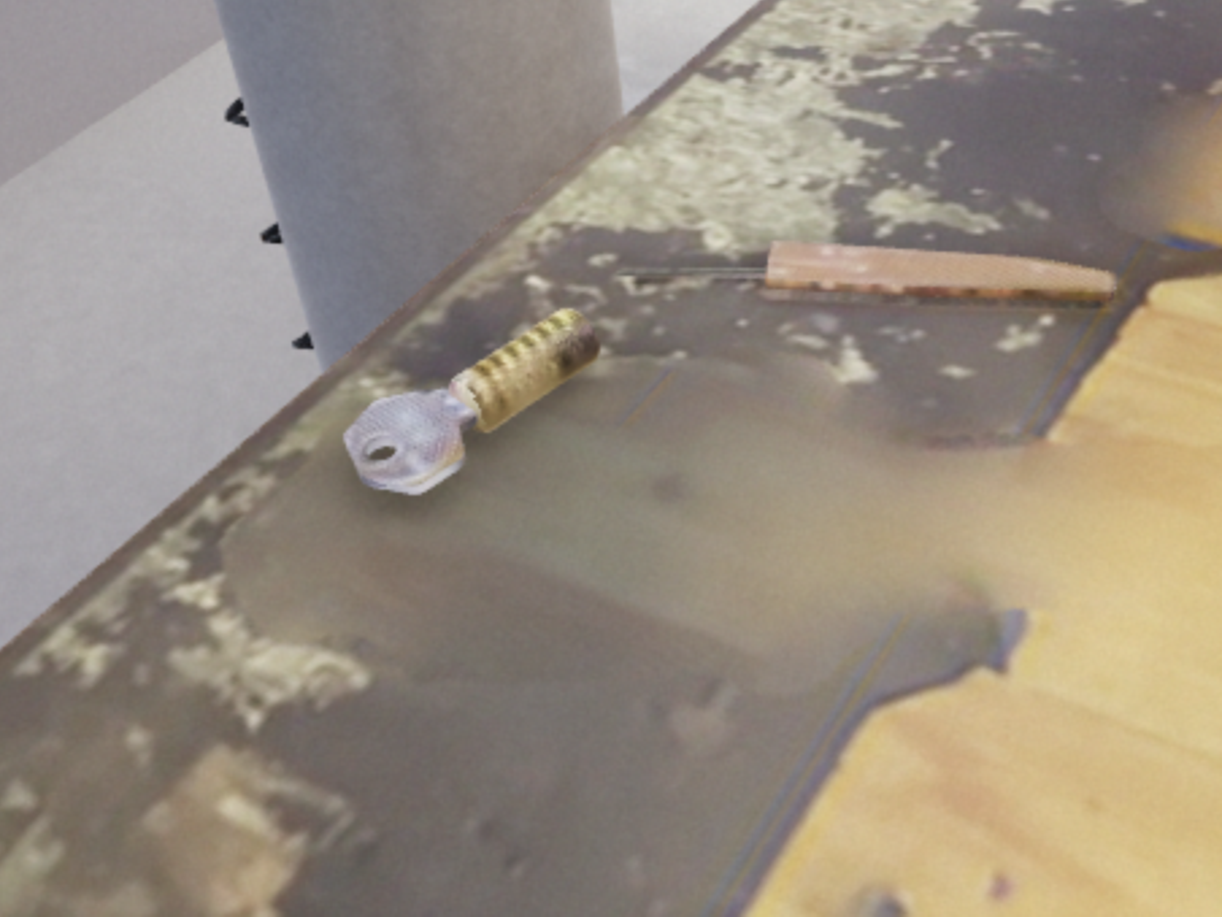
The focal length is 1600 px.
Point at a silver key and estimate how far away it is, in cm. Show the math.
Location: (428, 447)
Edge pixels: (356, 467), (599, 346)
Size in pixels = sqrt((599 - 356)^2 + (467 - 346)^2) = 271 px
True size: about 5.2 cm
Distance = focal length * true size / size in pixels = 1600 * 5.2 / 271 = 30.7 cm
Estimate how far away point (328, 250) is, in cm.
74.7
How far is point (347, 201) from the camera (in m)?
0.720
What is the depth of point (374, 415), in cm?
30.0
